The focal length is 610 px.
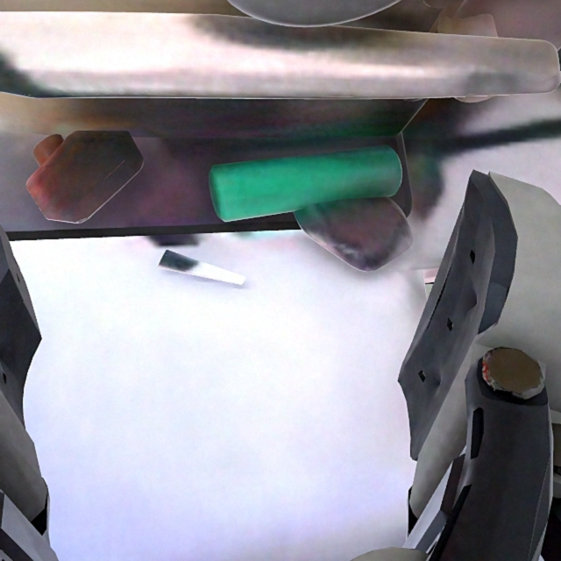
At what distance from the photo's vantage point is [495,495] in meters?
0.07

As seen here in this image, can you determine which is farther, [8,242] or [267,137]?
[267,137]

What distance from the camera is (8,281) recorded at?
105 millimetres

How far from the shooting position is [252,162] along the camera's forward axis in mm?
176

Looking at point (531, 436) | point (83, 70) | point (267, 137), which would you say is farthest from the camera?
point (267, 137)

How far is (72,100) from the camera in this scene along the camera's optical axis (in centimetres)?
16.5

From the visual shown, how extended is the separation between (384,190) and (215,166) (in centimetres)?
5.1

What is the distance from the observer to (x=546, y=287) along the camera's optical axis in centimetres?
8.2

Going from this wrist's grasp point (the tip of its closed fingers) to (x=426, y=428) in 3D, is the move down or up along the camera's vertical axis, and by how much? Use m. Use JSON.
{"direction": "down", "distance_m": 0.042}

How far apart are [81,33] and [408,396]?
9.8 cm

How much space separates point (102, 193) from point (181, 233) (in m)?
0.03

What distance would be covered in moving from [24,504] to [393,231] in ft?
0.41

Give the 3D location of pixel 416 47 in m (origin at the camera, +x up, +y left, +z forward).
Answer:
(0.047, -0.028, 0.125)

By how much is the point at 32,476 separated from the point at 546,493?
0.245 feet

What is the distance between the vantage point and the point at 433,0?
5.29 inches

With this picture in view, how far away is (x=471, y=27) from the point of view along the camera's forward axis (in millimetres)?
138

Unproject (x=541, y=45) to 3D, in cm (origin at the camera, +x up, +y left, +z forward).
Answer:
(5.0, -5.6, 13.0)

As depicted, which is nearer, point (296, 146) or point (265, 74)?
point (265, 74)

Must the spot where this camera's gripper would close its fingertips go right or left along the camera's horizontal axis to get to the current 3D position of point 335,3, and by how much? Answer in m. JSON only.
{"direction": "right", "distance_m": 0.020}

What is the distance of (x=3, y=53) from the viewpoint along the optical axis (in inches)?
4.28

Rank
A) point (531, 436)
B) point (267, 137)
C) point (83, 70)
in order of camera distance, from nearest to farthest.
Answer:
point (531, 436), point (83, 70), point (267, 137)

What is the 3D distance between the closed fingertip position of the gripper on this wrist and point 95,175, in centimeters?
5.4

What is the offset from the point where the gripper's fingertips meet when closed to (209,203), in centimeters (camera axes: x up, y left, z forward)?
(1.0, 1.1, 5.6)

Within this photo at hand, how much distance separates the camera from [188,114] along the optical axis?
0.579 ft

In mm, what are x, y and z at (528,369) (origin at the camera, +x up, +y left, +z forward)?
(-11, -31, 78)

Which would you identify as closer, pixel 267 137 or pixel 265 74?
pixel 265 74

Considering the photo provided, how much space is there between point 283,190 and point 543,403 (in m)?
0.11
